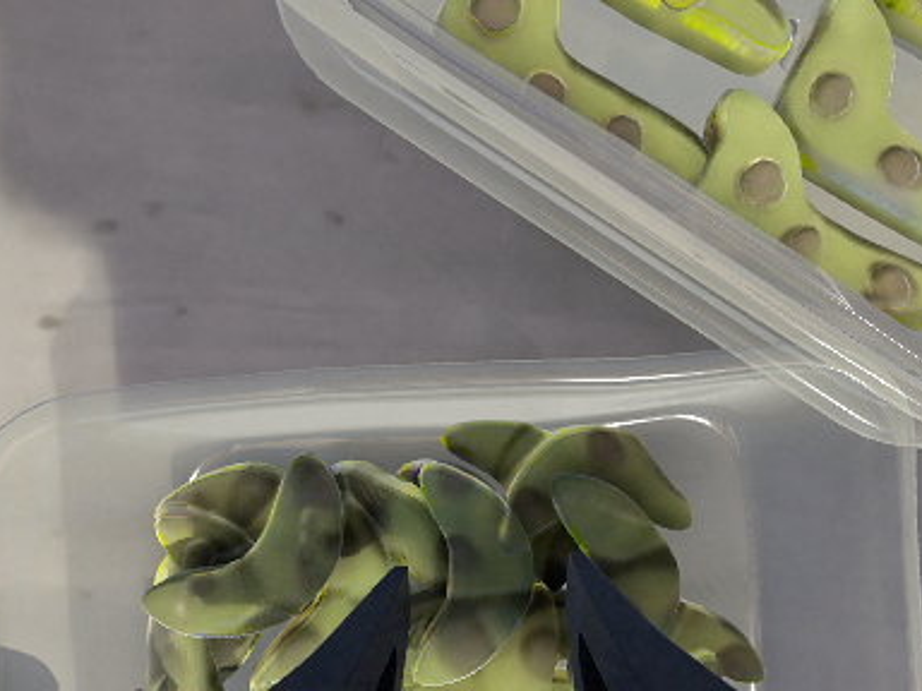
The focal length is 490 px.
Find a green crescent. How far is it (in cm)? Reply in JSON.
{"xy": [493, 538], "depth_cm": 11.4}
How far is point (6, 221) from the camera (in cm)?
13.7
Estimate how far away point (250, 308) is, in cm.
13.9
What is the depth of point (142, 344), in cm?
13.7
